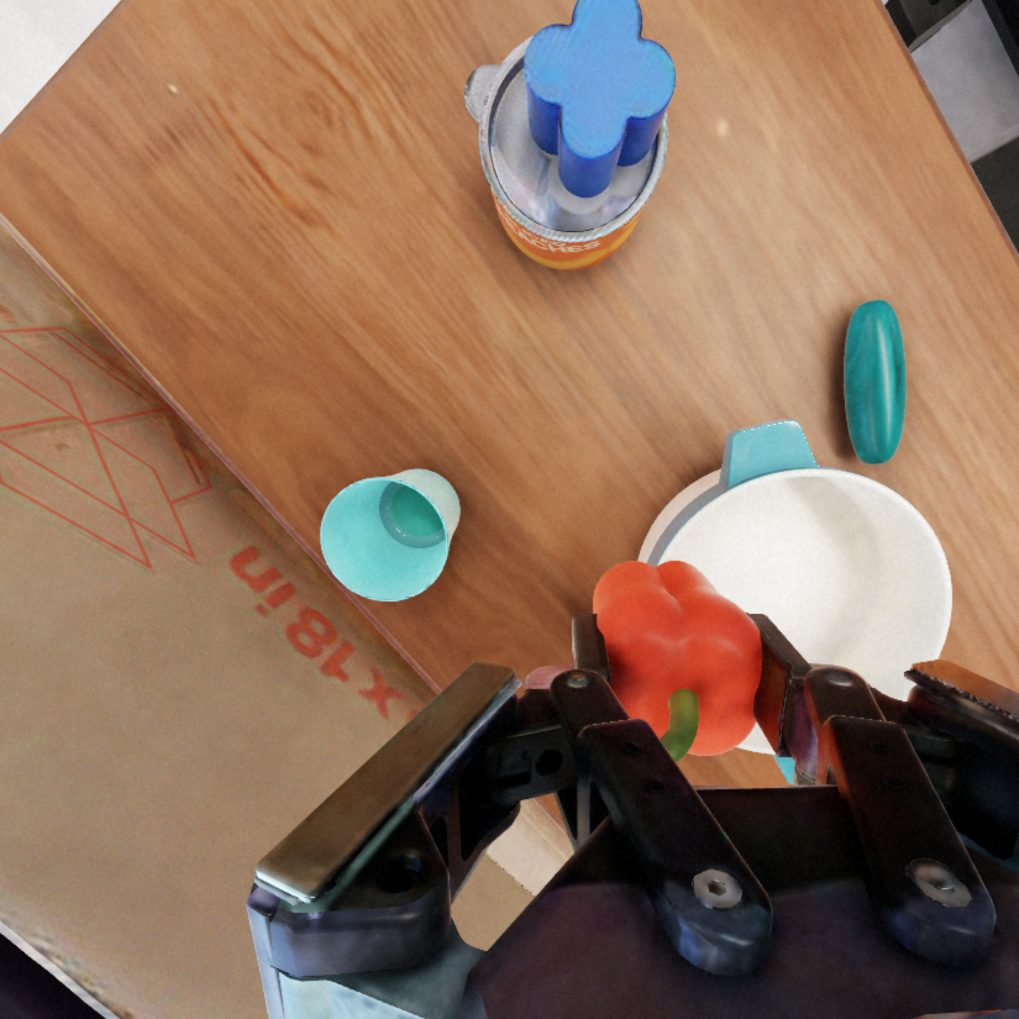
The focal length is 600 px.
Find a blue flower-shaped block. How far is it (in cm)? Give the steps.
Pixel: (598, 93)
Edge pixels: (555, 23), (643, 157)
Span in pixels = √((643 - 555)² + (157 - 23)²) = 160 px
Actual span ≈ 4.8 cm
Depth = focal length × actual span / span in pixels = 600 × 4.8 / 160 = 18.0 cm
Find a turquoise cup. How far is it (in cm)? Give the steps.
Pixel: (382, 547)
Edge pixels: (322, 552), (458, 523)
Span in pixels = √((458 - 322)² + (552 - 523)²) = 139 px
Actual span ≈ 5.9 cm
Depth = focal length × actual span / span in pixels = 600 × 5.9 / 139 = 25.5 cm
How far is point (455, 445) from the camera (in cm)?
28.5
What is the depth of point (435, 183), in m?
0.256
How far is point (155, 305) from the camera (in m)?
0.269
